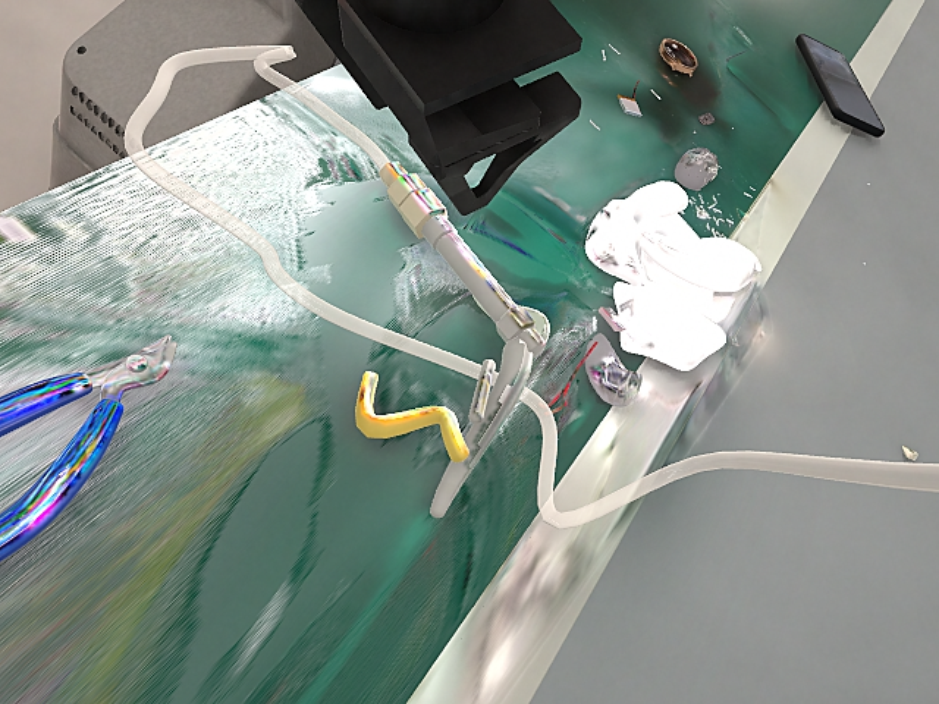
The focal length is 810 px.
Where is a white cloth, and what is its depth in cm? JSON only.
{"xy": [655, 267], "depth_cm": 61.8}
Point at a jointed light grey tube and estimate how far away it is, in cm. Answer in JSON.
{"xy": [408, 191], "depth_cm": 50.5}
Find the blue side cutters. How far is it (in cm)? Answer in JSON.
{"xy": [43, 399], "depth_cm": 33.8}
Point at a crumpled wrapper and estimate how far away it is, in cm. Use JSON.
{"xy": [609, 377], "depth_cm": 51.9}
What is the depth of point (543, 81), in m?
0.32
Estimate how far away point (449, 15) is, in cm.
27.5
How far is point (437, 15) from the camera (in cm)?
27.3
